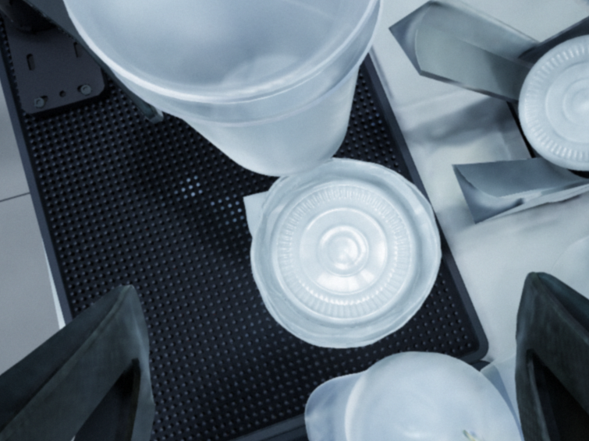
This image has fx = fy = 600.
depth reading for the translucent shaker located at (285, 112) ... 17.3 cm
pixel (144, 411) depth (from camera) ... 9.8 cm
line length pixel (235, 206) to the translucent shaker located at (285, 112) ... 31.7 cm
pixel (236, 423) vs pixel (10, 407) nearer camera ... Pixel (10, 407)
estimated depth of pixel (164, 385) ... 46.4 cm
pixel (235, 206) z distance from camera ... 48.5 cm
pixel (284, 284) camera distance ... 37.9 cm
